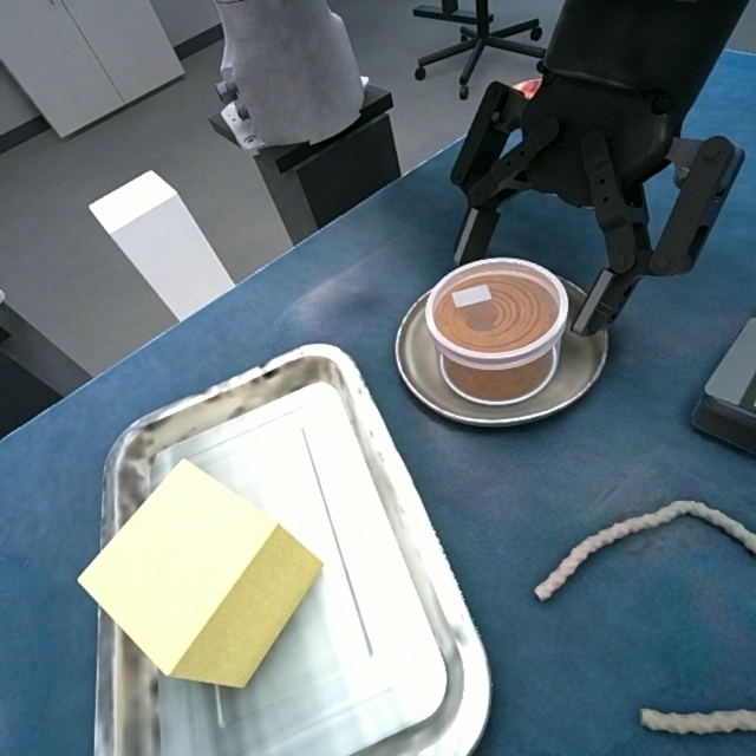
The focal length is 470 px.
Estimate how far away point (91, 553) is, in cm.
30.4
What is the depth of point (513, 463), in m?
0.275
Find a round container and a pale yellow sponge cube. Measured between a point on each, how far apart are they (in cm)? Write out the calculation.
Round container: at (509, 305), depth: about 27.5 cm
Pale yellow sponge cube: at (213, 558), depth: about 20.7 cm
Offset in the image plane: about 19.3 cm
Depth offset = 27.5 - 20.7 = 6.8 cm
Distance = sqrt(offset in the image plane^2 + depth offset^2) = sqrt(19.3^2 + 6.8^2) = 20.5 cm
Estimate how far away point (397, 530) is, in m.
0.261
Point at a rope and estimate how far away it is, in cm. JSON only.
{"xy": [645, 523], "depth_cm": 23.6}
